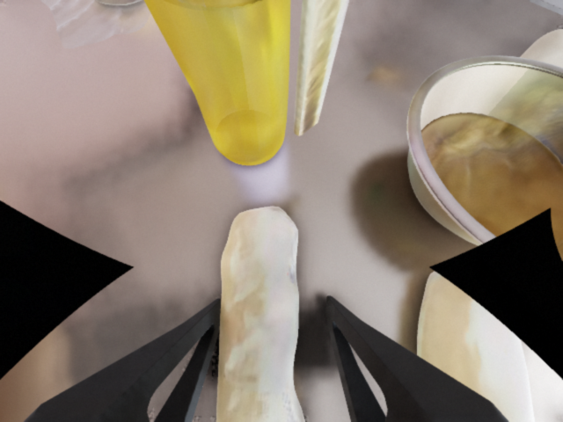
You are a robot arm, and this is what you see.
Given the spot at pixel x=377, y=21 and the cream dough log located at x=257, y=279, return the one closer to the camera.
the cream dough log located at x=257, y=279
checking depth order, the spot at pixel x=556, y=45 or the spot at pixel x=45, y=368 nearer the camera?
the spot at pixel x=45, y=368
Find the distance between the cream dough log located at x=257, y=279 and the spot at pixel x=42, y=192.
202mm
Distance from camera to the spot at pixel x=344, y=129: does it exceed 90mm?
yes
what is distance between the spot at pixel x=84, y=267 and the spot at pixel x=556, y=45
369mm
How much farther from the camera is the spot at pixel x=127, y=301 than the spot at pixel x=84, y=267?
106mm
